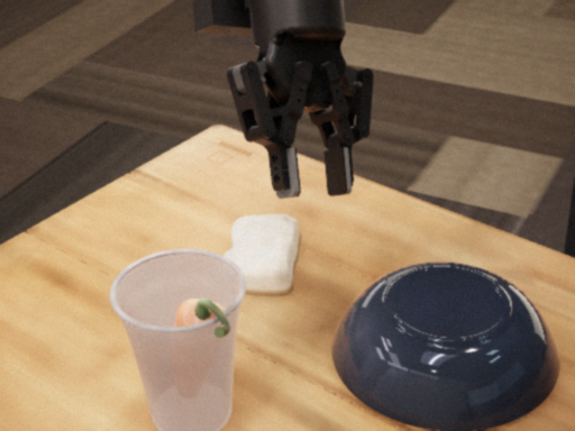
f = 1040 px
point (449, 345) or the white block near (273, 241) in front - point (449, 345)
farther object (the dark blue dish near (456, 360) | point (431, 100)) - point (431, 100)
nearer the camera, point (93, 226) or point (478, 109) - point (93, 226)
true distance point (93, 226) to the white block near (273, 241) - 0.21 m
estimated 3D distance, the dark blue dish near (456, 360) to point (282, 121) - 0.24 m
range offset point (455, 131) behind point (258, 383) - 1.42 m
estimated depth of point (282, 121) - 0.80 m
